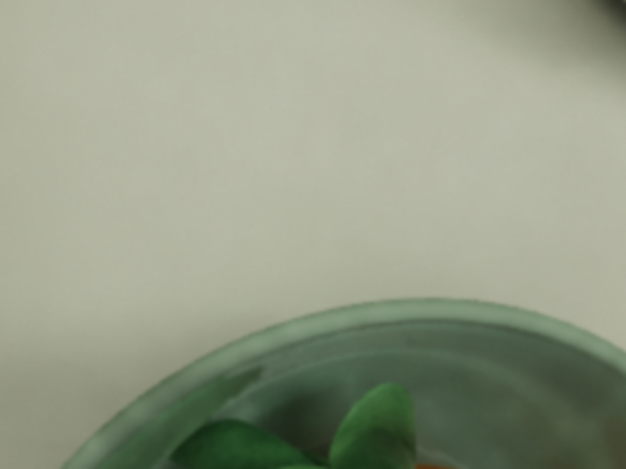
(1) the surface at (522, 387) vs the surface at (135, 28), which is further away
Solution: surface at (135, 28)
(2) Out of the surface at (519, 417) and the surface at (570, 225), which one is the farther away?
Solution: surface at (570, 225)
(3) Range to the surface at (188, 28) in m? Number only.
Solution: 0.184
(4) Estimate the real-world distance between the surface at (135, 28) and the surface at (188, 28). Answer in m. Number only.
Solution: 0.014
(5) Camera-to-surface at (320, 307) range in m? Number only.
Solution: 0.187
